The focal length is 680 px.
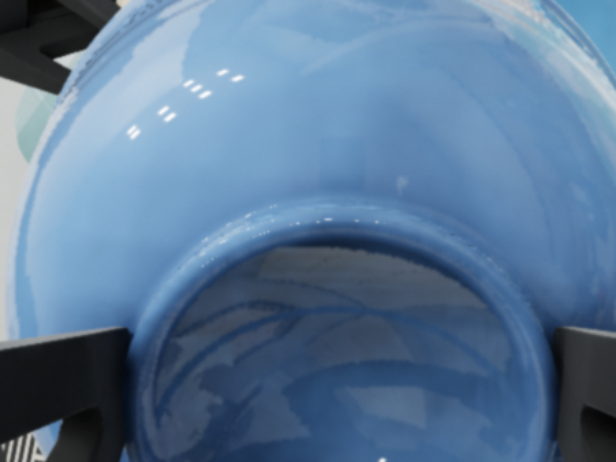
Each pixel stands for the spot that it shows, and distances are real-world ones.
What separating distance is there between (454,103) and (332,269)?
0.03 meters

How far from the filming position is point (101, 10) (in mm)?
270

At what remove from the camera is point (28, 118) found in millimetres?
633

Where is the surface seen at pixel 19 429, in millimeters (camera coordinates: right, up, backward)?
(-31, -21, -76)

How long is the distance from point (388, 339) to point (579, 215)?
0.119ft

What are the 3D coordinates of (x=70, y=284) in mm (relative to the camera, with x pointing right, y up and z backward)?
(-38, -9, -114)

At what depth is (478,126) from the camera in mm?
104

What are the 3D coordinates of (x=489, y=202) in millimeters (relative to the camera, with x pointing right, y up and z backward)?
(28, 4, -103)

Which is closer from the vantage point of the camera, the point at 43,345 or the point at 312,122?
the point at 43,345

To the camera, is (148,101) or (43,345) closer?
(43,345)

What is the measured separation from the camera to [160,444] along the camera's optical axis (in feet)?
0.37

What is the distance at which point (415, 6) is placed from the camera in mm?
114

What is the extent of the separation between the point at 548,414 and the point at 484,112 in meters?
0.05

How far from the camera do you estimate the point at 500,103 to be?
0.347 ft

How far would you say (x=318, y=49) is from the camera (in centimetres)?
10.7

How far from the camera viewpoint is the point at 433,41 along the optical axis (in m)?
0.11

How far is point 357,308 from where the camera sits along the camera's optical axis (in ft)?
0.34

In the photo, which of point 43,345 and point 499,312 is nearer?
point 43,345

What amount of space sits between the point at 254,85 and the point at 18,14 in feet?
0.83

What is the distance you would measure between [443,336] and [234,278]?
33 mm
